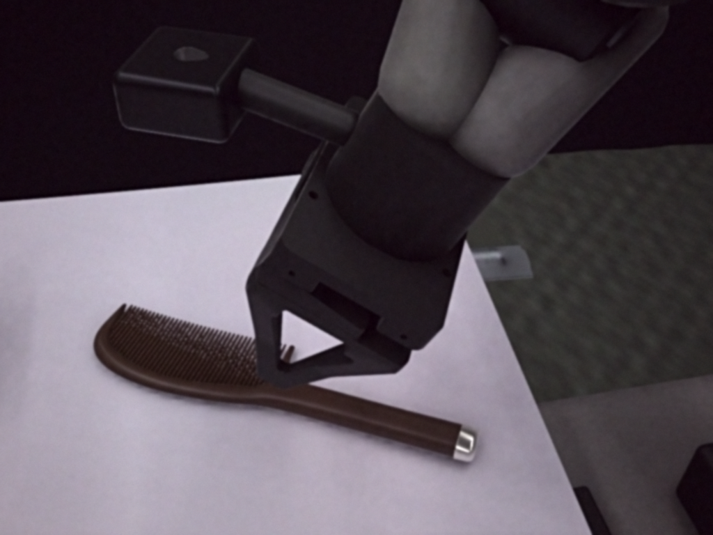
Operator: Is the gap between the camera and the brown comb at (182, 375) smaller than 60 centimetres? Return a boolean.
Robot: true
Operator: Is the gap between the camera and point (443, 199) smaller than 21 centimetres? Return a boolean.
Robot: false
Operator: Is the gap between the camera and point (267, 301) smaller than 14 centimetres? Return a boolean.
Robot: false
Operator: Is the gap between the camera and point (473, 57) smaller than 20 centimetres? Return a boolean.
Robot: false
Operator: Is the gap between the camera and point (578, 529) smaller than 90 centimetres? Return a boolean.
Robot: true
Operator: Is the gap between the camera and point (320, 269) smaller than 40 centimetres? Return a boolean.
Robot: true
